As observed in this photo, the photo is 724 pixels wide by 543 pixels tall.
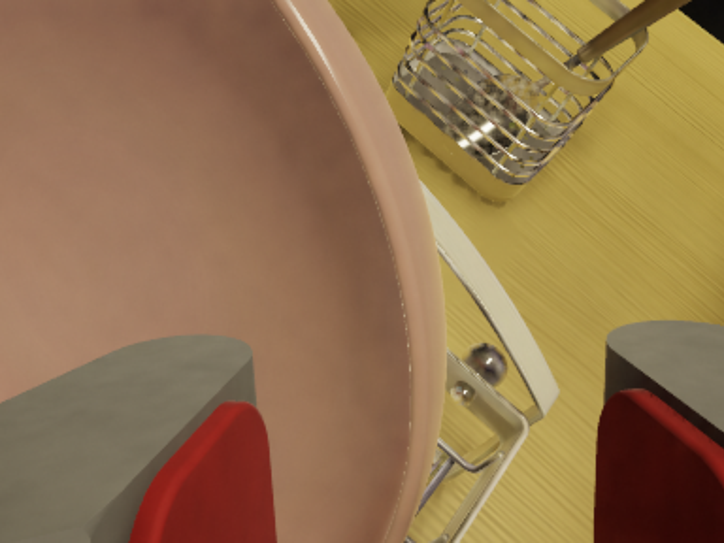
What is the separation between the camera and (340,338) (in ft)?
0.538

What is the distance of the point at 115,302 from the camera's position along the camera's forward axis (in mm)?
192

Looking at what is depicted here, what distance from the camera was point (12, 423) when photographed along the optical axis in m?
0.073

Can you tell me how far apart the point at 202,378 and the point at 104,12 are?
11.4 cm

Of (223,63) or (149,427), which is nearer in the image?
(149,427)

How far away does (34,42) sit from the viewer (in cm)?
17.5

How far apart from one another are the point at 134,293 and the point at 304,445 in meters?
0.059

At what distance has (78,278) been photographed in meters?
0.195

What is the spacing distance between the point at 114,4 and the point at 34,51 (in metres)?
0.028

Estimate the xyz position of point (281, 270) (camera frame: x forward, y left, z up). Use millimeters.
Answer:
(165, 18, 0)

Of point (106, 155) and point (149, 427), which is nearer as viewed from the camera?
point (149, 427)

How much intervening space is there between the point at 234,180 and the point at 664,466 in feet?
0.383

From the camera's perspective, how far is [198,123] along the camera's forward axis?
0.530ft

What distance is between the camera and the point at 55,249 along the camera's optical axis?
7.70 inches

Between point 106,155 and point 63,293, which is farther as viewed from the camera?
point 63,293

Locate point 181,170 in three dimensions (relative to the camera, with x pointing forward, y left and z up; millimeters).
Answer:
(168, 42, 23)

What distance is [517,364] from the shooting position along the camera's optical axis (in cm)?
23.2
